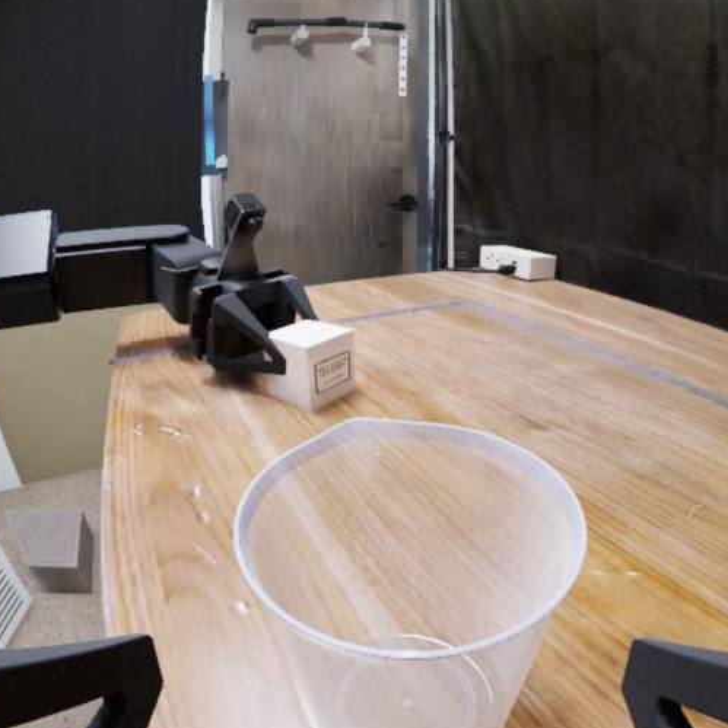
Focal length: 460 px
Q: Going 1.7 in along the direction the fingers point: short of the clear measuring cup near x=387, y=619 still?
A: yes
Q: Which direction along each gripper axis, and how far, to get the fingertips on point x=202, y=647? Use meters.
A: left 0.077 m; down 0.050 m; forward 0.073 m
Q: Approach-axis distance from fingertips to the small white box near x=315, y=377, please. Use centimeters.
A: roughly 25.8 cm
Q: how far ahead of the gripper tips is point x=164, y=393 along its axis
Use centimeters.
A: roughly 28.8 cm
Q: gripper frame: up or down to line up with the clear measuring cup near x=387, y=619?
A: down
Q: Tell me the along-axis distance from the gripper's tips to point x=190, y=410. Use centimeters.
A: roughly 26.1 cm
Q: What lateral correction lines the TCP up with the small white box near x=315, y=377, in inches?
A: left 2.4 in
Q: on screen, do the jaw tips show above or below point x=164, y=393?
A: below
